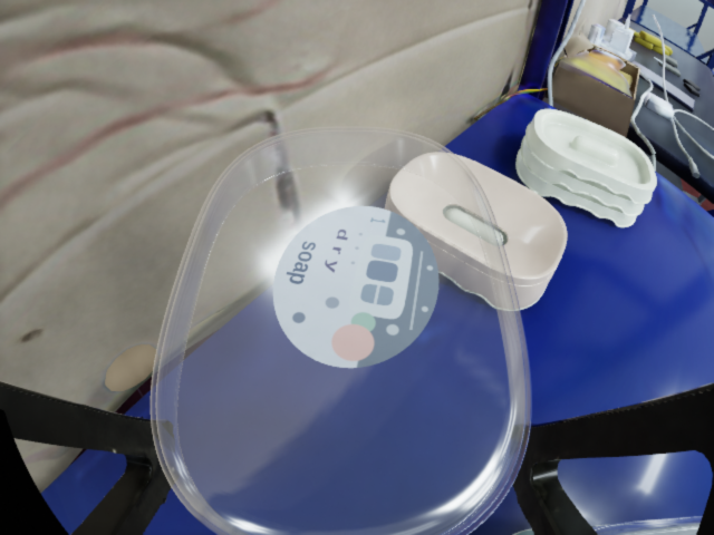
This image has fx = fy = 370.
What's the hand-relative offset to the wavy-edged oval trays @ (585, 158)?
(A) right by 209 millimeters, then down by 162 millimeters, then forward by 185 millimeters (B) right by 209 millimeters, then up by 162 millimeters, then forward by 185 millimeters (C) left by 209 millimeters, then down by 162 millimeters, then forward by 185 millimeters (D) left by 209 millimeters, then up by 162 millimeters, then forward by 185 millimeters
Answer: B
